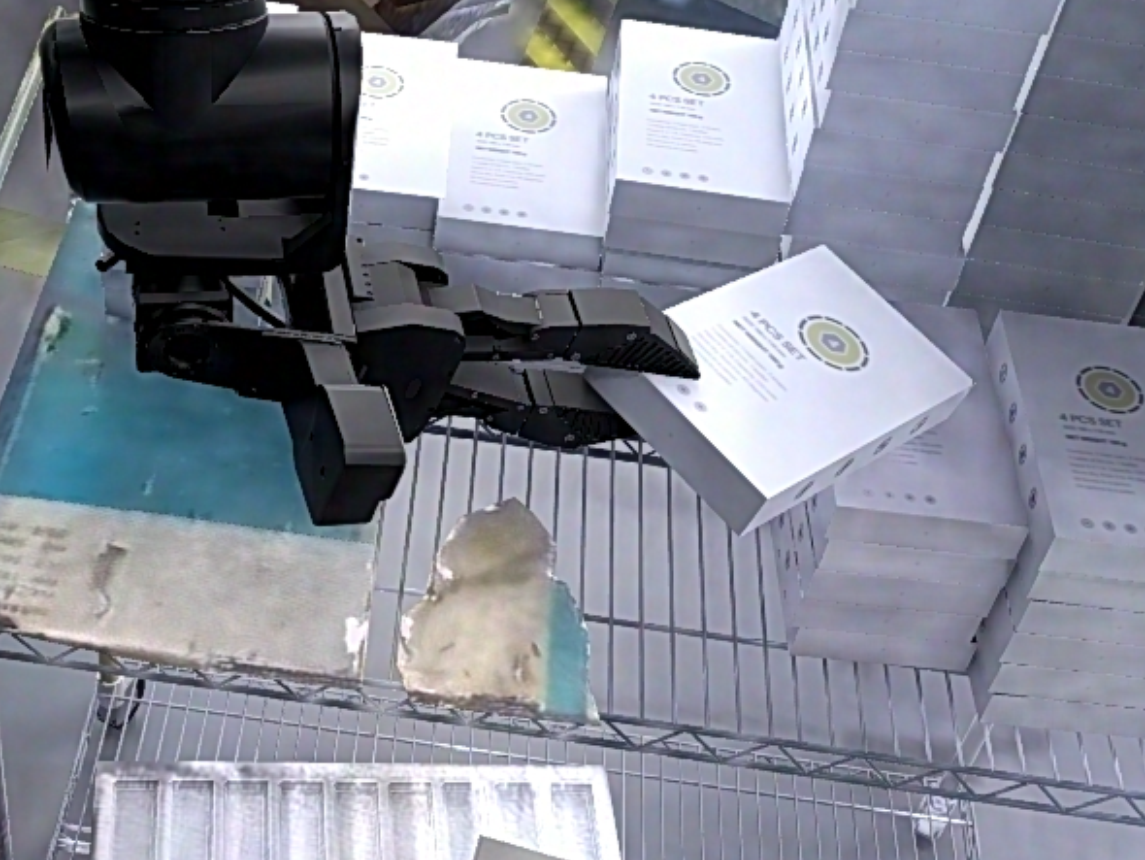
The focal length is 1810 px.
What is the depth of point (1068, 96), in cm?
108.4
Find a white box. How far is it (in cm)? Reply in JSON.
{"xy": [765, 428], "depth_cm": 87.2}
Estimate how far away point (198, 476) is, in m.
1.218
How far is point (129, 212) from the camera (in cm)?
78.3
